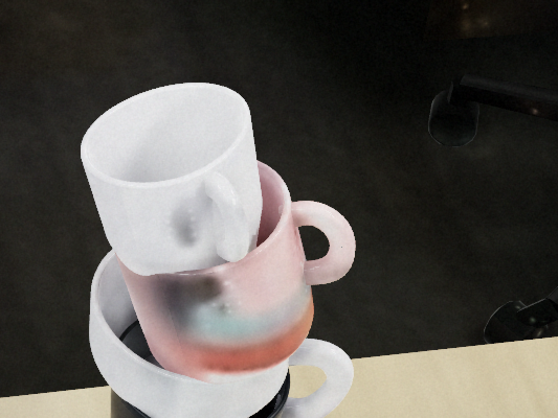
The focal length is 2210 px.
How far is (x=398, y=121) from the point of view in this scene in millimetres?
2718

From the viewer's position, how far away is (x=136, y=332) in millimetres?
912

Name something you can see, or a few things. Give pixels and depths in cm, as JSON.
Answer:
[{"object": "white mug", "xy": [162, 169], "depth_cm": 85.4}, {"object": "small pink mug", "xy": [228, 322], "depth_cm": 82.6}]

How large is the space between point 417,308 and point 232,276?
5.511 ft

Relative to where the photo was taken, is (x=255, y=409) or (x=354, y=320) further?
(x=354, y=320)

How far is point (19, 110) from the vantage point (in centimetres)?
262.7

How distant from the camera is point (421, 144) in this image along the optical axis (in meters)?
2.692

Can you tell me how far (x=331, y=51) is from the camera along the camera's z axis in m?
2.800

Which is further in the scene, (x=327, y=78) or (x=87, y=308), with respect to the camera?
(x=327, y=78)

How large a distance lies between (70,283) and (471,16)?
2.330ft

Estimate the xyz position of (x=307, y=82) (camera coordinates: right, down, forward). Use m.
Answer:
(0.035, -0.158, 2.748)

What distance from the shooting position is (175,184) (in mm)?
785

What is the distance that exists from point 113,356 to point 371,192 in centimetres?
175.7

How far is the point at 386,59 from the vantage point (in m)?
2.806

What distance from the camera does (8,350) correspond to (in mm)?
2342

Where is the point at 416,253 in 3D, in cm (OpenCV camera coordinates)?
(15.8, 5.1, 254.8)

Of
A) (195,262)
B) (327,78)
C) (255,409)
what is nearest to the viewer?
(195,262)

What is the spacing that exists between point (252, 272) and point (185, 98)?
7.5cm
